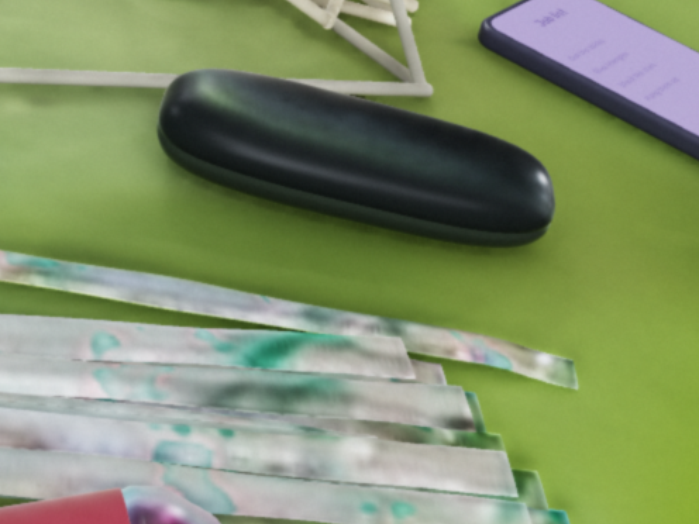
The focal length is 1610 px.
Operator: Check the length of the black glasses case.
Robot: 128 millimetres
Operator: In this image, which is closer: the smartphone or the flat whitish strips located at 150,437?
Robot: The flat whitish strips
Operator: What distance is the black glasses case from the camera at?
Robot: 489 millimetres
